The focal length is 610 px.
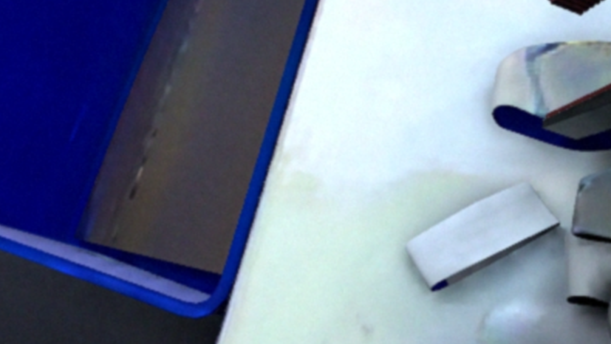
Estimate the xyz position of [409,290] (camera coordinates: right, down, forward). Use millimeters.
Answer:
(64, 73, 378)

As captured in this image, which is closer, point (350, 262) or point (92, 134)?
point (350, 262)

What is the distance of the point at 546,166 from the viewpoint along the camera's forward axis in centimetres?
37.7

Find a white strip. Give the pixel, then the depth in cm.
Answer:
(515,227), 35.9 cm

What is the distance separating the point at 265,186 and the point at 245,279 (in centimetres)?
6.8

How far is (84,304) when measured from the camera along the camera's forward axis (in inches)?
53.19

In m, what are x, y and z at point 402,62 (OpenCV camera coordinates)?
(0.070, -0.078, 0.438)

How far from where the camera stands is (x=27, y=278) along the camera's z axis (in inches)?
56.45

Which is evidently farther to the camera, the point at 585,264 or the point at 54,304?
the point at 54,304

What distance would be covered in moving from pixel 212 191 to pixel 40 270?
811mm

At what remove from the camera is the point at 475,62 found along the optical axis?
418mm

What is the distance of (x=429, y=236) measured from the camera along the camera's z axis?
0.37 metres

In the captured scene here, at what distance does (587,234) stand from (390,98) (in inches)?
6.39

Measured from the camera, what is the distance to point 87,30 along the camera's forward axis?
0.87 m

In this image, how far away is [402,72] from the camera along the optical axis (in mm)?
435

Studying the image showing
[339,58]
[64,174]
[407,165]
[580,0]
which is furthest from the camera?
[64,174]

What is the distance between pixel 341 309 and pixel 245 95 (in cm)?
52.8

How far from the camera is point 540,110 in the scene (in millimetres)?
361
